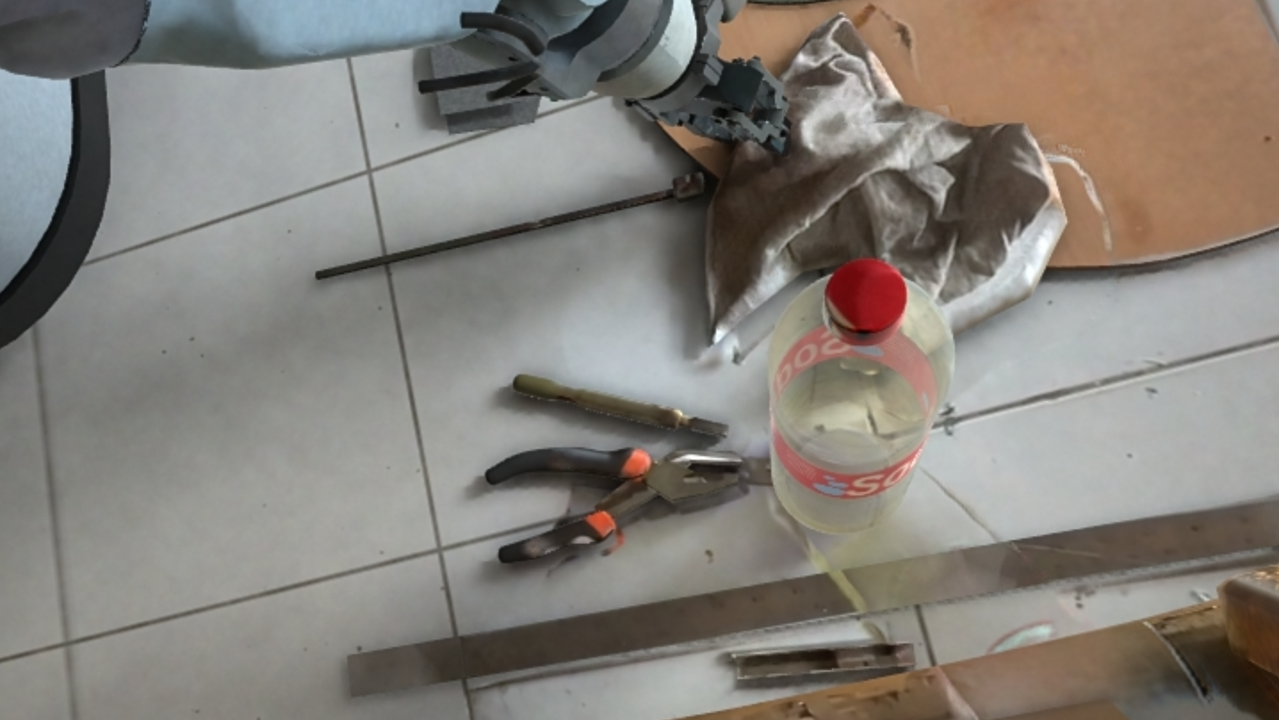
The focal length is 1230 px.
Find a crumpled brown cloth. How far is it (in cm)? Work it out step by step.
Position in the image: (985, 188)
Endpoints: (732, 152), (997, 314)
Size in the image = √((997 − 732)² + (314 − 152)²) = 311 px
Real size ≈ 20.6 cm
Distance = focal length × real size / size in the image = 1230 × 20.6 / 311 = 81.5 cm
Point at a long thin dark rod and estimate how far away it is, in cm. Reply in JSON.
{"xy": [690, 189], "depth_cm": 86.7}
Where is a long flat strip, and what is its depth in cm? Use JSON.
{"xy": [1242, 526], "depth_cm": 73.7}
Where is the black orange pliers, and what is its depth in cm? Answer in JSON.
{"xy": [636, 478], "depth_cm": 83.4}
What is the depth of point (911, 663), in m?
0.765
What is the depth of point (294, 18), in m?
0.453
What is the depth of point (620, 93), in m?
0.690
